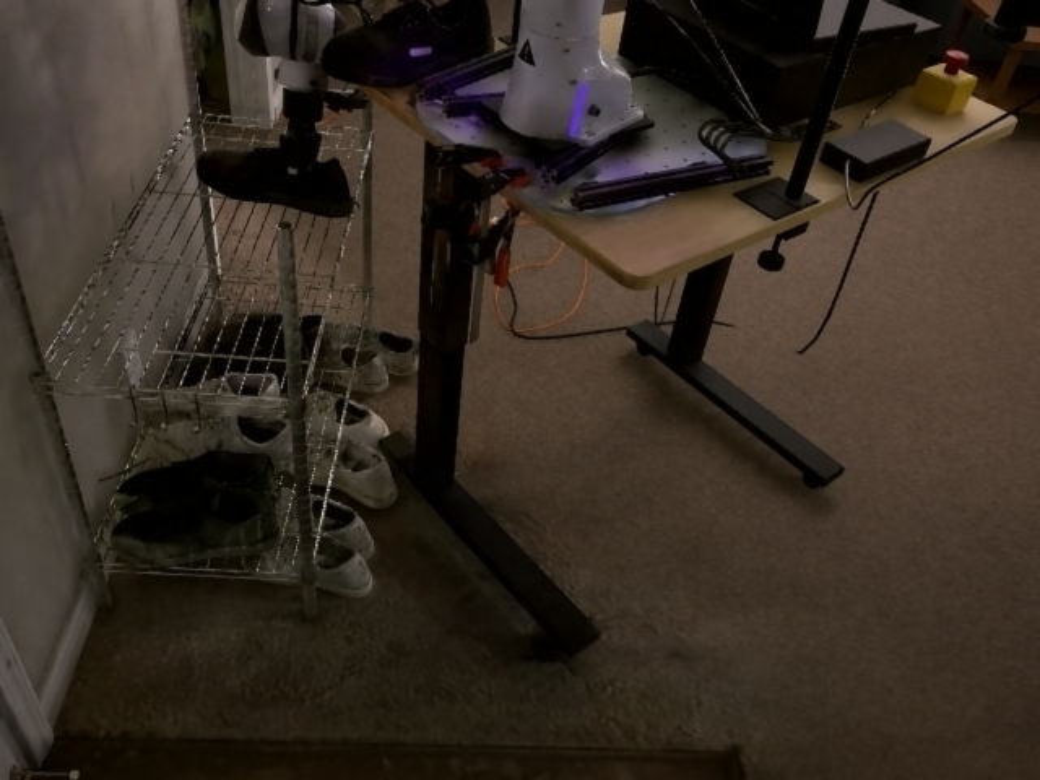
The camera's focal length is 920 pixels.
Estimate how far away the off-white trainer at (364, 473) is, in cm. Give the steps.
True span ≈ 11.2 cm
Endpoints: (353, 496), (376, 451)
Apparent span = √((376 − 353)² + (496 − 451)²) = 51 px
Distance = focal length × true span ÷ apparent span = 920 × 11.2 ÷ 51 = 202.0 cm
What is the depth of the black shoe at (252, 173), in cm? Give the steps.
True span ≈ 30.7 cm
Endpoints: (196, 164), (349, 190)
Apparent span = √((349 − 196)² + (190 − 164)²) = 155 px
Distance = focal length × true span ÷ apparent span = 920 × 30.7 ÷ 155 = 182.2 cm
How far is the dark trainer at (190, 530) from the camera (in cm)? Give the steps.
True span ≈ 11.2 cm
Endpoints: (186, 500), (194, 560)
Apparent span = √((194 − 186)² + (560 − 500)²) = 61 px
Distance = focal length × true span ÷ apparent span = 920 × 11.2 ÷ 61 = 168.9 cm
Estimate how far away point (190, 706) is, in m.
1.631
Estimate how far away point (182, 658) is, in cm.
169.7
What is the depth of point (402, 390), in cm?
231.0
